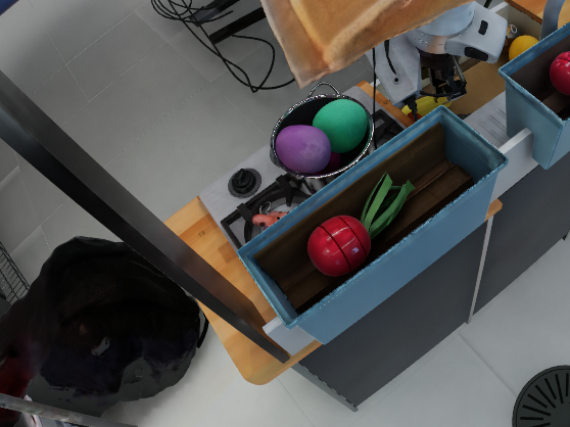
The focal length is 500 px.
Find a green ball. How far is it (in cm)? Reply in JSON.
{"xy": [332, 120], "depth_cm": 56.9}
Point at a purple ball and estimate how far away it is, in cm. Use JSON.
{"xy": [294, 140], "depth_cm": 55.2}
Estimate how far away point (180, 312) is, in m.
1.200
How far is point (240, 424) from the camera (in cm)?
115.9
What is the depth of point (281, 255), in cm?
49.4
